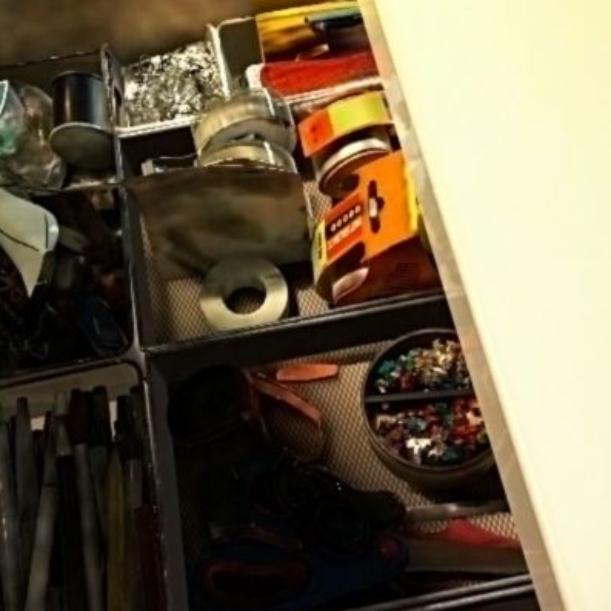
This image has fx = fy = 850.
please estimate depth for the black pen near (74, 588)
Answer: 0.423 m
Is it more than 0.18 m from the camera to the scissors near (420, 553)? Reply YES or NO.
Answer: YES
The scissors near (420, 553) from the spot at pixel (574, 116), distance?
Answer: 0.236 m
